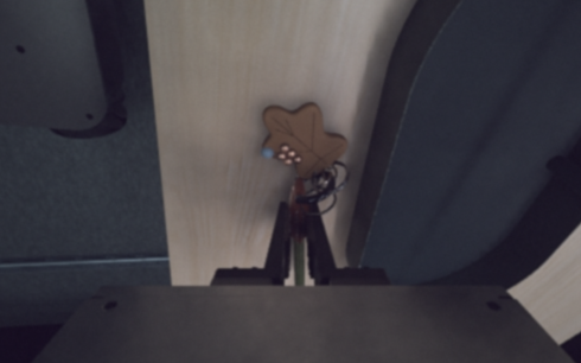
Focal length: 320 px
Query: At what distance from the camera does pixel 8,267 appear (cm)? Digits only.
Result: 125.0
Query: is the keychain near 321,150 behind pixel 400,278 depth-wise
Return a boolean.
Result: false
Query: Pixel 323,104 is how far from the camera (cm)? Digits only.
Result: 17.0
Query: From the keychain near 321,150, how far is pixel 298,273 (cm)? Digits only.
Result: 8.9
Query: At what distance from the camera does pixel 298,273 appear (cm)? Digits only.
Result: 21.6
